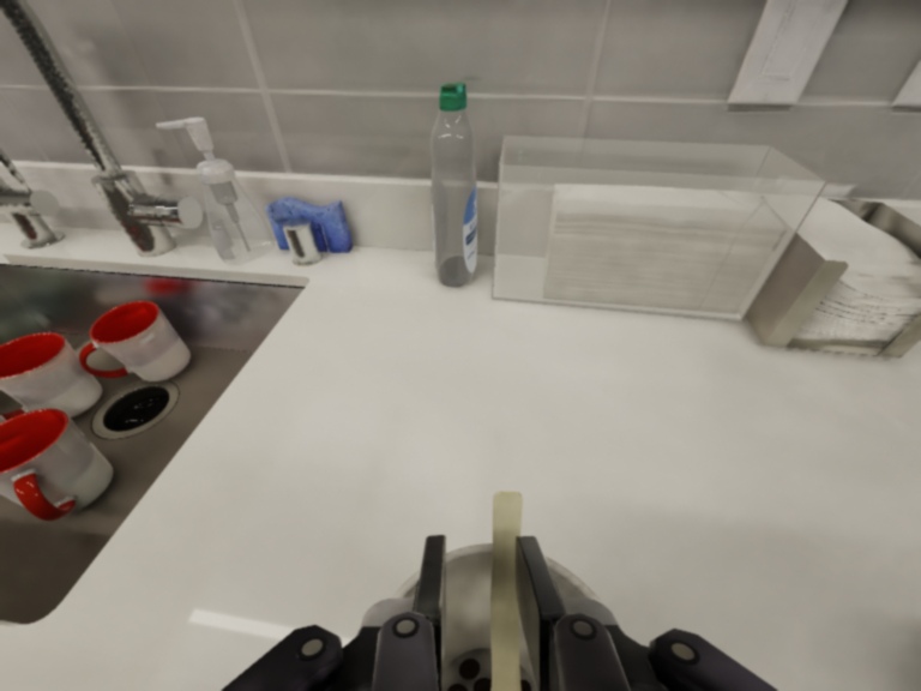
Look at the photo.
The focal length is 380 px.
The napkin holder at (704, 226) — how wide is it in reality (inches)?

8 in

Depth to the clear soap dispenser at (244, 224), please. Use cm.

54 cm

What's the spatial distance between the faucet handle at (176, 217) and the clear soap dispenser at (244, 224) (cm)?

9 cm

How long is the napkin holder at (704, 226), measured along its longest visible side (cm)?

31 cm

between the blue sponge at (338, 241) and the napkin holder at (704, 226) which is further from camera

the blue sponge

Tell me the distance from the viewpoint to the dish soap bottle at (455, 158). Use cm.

41 cm

